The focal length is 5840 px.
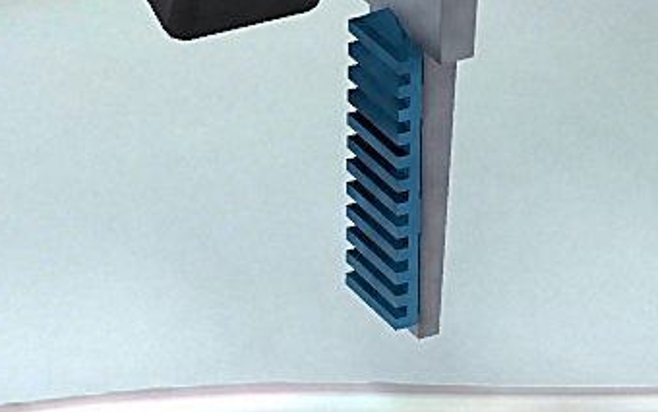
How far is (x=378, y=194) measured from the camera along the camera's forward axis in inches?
34.74

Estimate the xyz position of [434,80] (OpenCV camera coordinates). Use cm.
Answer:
(1.6, -1.9, 87.0)

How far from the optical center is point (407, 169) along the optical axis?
87.6 centimetres

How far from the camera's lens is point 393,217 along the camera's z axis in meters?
0.88

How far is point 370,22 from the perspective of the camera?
0.88 m

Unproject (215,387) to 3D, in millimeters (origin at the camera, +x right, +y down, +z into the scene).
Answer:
(-18, 29, 940)

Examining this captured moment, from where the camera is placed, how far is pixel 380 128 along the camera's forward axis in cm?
87.7

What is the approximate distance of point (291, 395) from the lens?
93.9 cm

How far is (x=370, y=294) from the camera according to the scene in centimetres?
89.3

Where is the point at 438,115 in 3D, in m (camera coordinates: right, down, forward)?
(0.016, -0.014, 0.873)

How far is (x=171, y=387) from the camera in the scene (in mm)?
940

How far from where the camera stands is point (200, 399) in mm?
938
